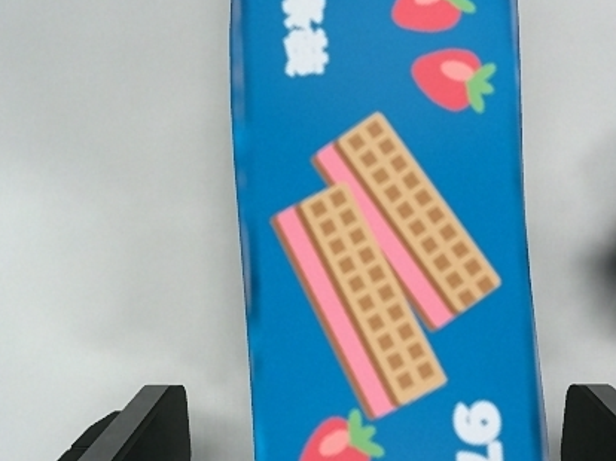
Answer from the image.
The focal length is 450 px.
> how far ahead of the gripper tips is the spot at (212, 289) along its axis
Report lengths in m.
Estimated 0.029 m.
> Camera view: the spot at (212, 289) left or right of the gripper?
Left.
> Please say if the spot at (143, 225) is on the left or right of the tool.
Easy: left.
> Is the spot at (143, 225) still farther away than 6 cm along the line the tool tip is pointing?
No
